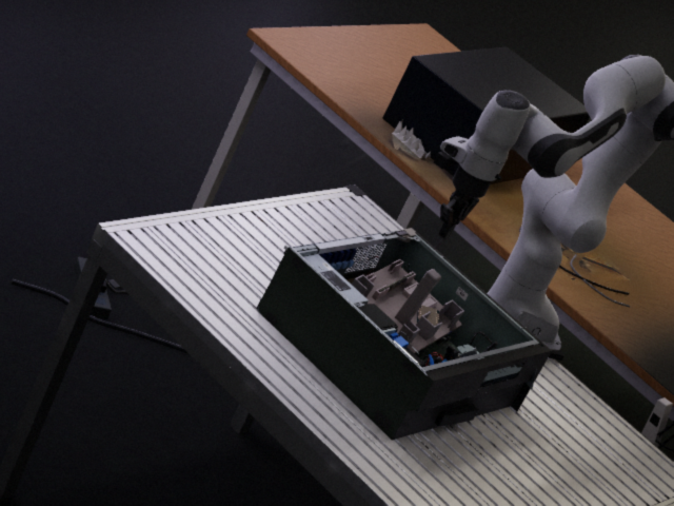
Comparing how far point x=243, y=390 and point x=475, y=246 are from the camera, the nearer is point x=243, y=390.
The crumpled paper at x=419, y=151 is at a depth of 5.16 m.
In this image, the depth of point x=313, y=307 is roughly 4.13 m.
